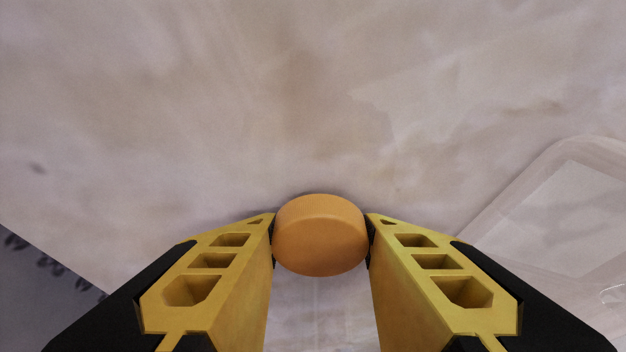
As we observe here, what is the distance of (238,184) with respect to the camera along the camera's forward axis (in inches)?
3.87

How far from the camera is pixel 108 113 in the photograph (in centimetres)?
8.1

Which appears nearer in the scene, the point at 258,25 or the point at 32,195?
the point at 258,25

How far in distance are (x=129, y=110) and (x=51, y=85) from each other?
0.024m

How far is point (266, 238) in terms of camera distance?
81 mm

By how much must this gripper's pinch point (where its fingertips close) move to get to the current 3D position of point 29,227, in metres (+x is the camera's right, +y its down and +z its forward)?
(-0.146, 0.006, 0.010)

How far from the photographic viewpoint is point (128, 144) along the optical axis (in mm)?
88

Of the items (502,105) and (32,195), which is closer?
(502,105)

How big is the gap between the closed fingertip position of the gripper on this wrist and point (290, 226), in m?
0.024

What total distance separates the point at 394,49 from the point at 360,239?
0.218 ft

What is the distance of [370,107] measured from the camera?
0.264 feet

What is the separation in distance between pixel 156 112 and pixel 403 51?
0.089 metres

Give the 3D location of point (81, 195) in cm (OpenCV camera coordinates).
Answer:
(-10.6, 0.9, 10.1)

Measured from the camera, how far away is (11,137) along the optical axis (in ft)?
0.281

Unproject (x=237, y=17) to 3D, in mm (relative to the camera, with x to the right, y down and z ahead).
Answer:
(-22, -47, 66)

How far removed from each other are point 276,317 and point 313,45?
17.4cm

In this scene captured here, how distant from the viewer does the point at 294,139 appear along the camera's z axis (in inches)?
3.42

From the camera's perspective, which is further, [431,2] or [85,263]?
[85,263]

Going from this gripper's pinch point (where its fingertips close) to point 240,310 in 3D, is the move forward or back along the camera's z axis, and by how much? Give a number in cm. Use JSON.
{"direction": "back", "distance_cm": 4.7}

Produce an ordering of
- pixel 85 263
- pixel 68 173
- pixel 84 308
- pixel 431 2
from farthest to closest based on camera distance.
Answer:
pixel 84 308 → pixel 85 263 → pixel 68 173 → pixel 431 2

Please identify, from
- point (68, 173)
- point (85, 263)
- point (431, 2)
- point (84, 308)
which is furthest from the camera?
point (84, 308)

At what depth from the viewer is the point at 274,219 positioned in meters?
0.091

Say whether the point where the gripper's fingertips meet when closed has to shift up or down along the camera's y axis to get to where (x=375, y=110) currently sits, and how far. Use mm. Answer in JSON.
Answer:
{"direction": "up", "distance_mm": 44}

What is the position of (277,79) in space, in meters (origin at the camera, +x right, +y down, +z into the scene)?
(-0.012, -0.033, 0.075)

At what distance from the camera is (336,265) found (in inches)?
3.72

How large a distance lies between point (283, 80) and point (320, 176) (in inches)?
1.63

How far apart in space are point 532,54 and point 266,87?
87mm
